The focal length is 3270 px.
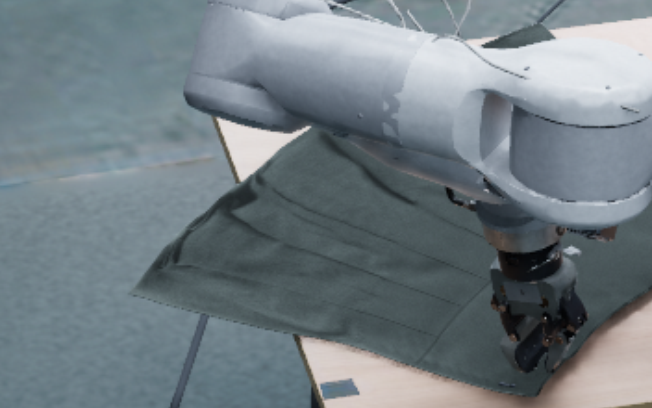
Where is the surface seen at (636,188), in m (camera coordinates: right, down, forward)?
(0.235, -0.012, 2.475)

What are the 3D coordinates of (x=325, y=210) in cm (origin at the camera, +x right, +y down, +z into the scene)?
(-0.1, 0.6, 318.3)

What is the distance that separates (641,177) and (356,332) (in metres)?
0.616

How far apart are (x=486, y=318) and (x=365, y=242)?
162 millimetres

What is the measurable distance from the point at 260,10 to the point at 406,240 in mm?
618

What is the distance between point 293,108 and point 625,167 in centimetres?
27.6

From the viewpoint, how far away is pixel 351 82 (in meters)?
2.521

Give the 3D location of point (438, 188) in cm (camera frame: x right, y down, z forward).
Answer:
(11.0, -1.6, 321.5)

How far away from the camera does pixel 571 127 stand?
2436mm

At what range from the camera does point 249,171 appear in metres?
3.241

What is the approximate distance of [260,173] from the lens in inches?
127.13

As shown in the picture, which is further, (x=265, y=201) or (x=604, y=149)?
(x=265, y=201)

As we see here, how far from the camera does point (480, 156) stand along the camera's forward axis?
2.510 meters

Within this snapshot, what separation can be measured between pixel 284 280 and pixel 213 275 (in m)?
0.067

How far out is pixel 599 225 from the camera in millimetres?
2473

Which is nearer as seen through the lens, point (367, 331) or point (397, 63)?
point (397, 63)

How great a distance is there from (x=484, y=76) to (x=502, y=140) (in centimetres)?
7.8

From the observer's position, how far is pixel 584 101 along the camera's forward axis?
2425 millimetres

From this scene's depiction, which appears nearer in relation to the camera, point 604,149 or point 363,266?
point 604,149

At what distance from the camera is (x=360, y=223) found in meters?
3.167

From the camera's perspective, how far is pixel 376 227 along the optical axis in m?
3.163
